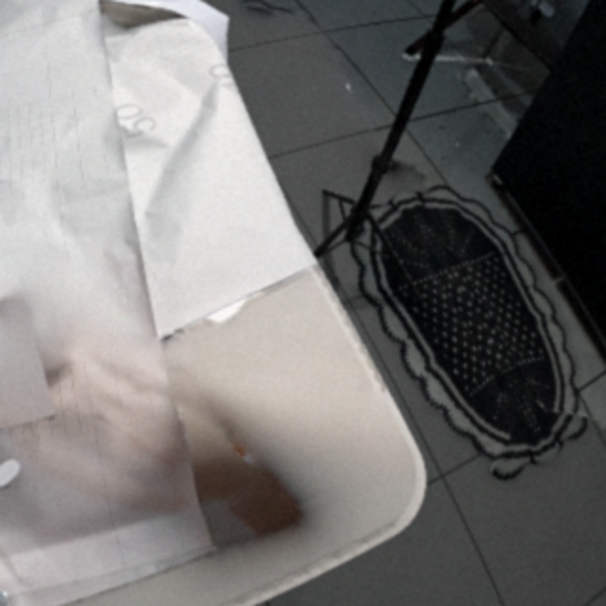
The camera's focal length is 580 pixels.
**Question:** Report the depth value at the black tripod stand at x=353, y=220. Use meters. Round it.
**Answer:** 1.3

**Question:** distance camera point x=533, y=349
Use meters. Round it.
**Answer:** 1.4

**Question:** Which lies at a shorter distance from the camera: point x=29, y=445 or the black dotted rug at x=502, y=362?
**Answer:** point x=29, y=445

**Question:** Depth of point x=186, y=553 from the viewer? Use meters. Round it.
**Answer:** 0.3

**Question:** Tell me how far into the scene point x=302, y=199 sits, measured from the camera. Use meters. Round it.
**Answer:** 1.5

